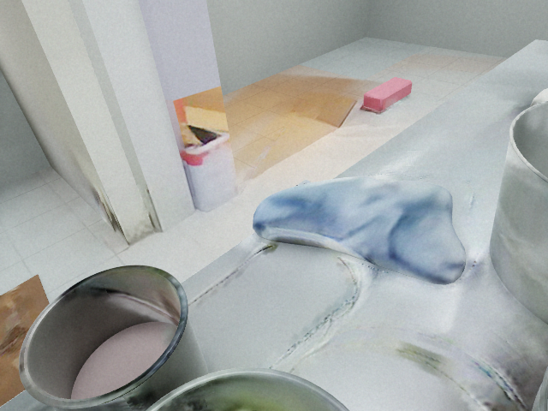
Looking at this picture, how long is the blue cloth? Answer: 217 mm
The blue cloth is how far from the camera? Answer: 396 mm
